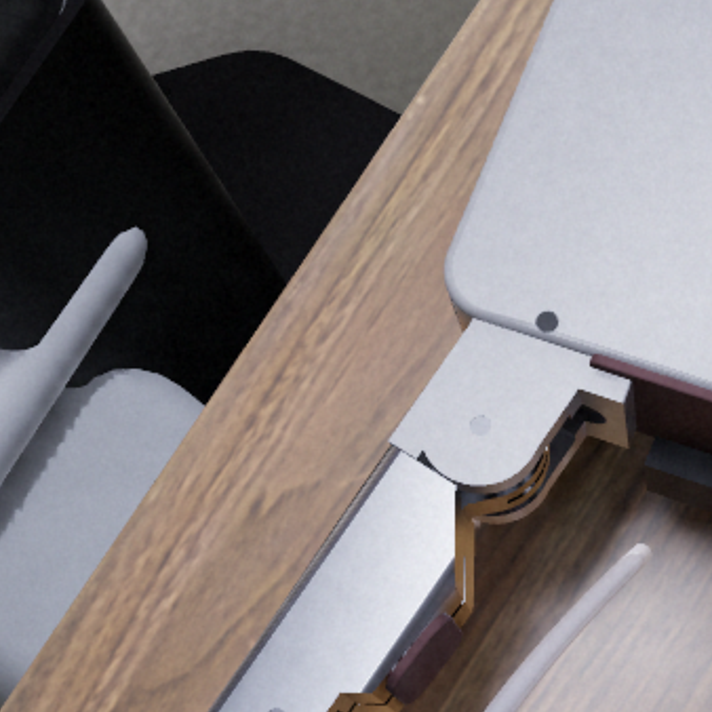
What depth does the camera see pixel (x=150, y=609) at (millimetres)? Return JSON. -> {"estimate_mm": 469}
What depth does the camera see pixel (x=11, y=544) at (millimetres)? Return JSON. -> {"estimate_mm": 799}
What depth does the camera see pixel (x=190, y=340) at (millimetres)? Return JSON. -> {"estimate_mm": 878}
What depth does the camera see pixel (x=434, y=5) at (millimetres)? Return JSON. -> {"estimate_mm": 1526}
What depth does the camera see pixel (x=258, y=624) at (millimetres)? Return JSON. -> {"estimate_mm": 461}
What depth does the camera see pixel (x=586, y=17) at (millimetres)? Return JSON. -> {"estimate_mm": 400}
